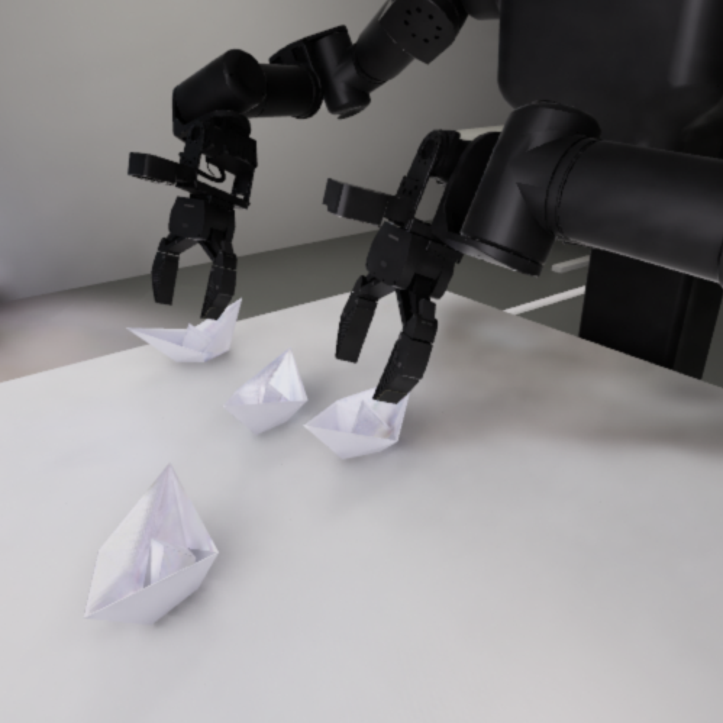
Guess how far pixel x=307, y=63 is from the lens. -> It's about 993mm away.
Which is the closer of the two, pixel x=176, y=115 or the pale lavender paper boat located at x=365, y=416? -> Going with the pale lavender paper boat located at x=365, y=416.
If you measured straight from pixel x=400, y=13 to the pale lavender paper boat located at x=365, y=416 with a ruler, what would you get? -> Around 510mm, point to point.
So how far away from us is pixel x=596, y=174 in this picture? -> 436mm, roughly.
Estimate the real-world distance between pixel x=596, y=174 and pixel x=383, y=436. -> My estimate is 357mm.
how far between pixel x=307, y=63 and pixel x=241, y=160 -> Around 261mm, point to point.
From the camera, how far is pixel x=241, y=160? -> Looks like 847mm.
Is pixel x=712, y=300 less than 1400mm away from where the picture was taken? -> yes
